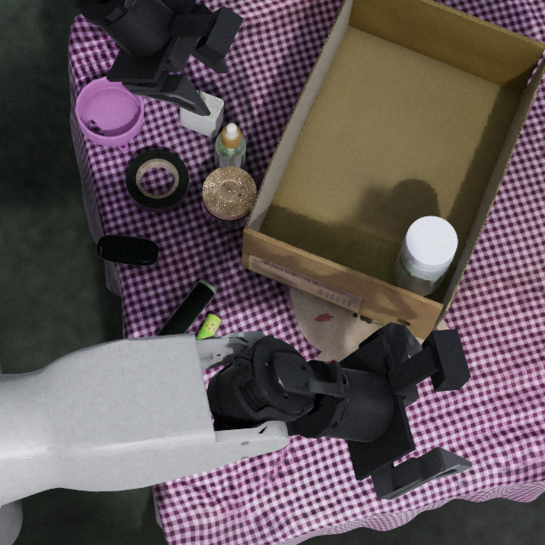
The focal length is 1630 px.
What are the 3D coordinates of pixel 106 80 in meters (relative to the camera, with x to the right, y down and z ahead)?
(-0.170, -0.196, 1.662)

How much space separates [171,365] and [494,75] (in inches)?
24.22

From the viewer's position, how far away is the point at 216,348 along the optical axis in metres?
1.265

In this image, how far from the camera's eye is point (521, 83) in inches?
66.09

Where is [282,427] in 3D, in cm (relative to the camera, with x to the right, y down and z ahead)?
(0.7, 11.7, 123.9)

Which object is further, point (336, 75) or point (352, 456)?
point (336, 75)

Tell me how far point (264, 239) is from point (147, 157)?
0.190m

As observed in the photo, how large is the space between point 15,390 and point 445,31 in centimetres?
65.5

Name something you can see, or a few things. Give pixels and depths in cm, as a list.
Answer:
- pink plastic container (112, 104): 167.5 cm
- black case (113, 245): 161.5 cm

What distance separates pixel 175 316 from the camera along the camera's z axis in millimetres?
1589

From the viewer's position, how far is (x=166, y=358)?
4.037ft

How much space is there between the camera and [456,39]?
1.652 m

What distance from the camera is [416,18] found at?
5.396 ft

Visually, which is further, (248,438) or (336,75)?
(336,75)

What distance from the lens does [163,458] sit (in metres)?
1.220

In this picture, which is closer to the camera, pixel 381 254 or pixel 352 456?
pixel 352 456

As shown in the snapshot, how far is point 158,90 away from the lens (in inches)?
60.42

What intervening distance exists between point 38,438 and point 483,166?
0.654 meters
